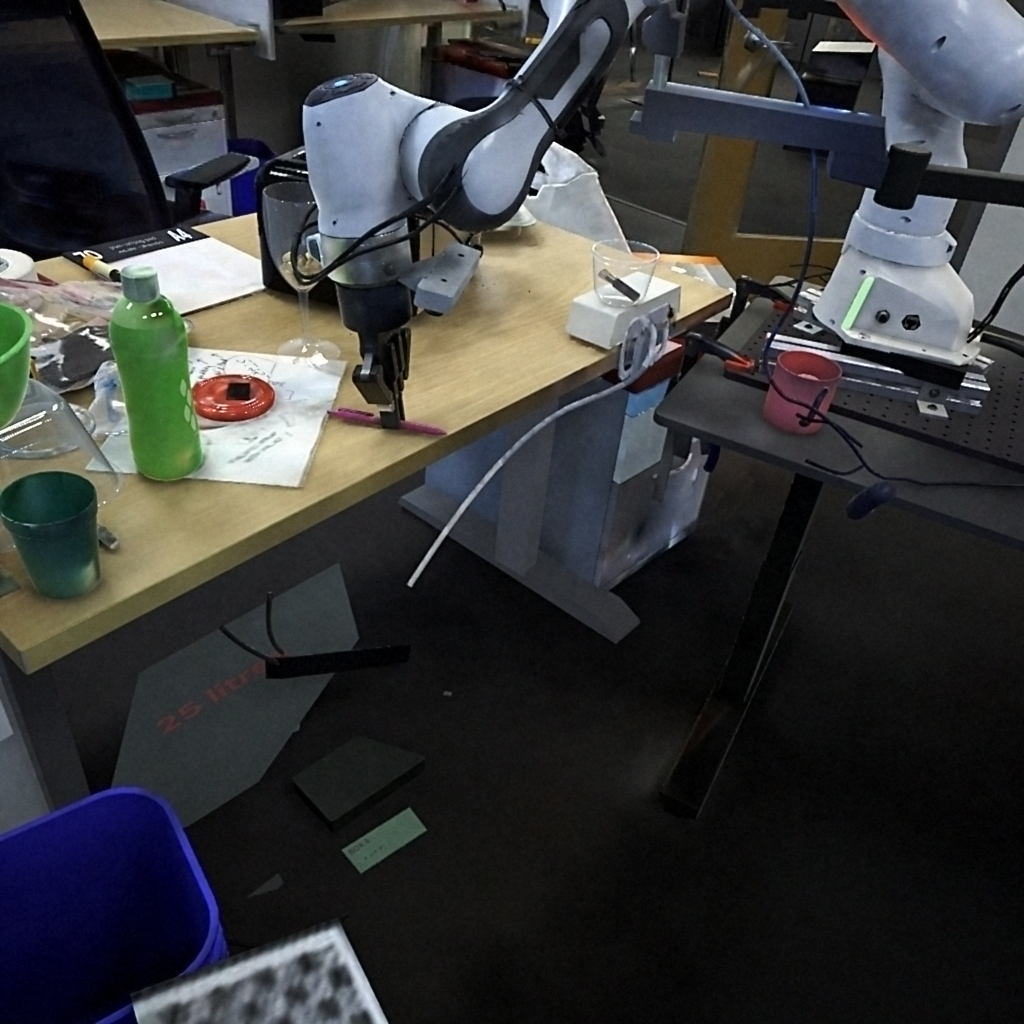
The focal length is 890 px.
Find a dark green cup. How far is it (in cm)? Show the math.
Position in the image: (53, 546)
Opposite edges: (47, 471), (52, 598)
Size in the image = sqrt((52 - 47)**2 + (598 - 471)**2) = 127 px
Physical size ~ 10.8 cm
Distance from the camera = focal length * physical size / size in the image = 890 * 10.8 / 127 = 75.7 cm
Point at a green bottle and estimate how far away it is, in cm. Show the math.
Position in the image: (136, 333)
Opposite edges: (136, 264), (172, 479)
Size in the image = sqrt((172 - 136)**2 + (479 - 264)**2) = 218 px
Physical size ~ 21.2 cm
Distance from the camera = focal length * physical size / size in the image = 890 * 21.2 / 218 = 86.6 cm
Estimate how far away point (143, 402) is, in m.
0.842
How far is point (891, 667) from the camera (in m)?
1.854
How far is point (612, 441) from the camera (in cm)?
171.2
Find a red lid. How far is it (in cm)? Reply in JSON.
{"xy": [248, 399], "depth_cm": 101.2}
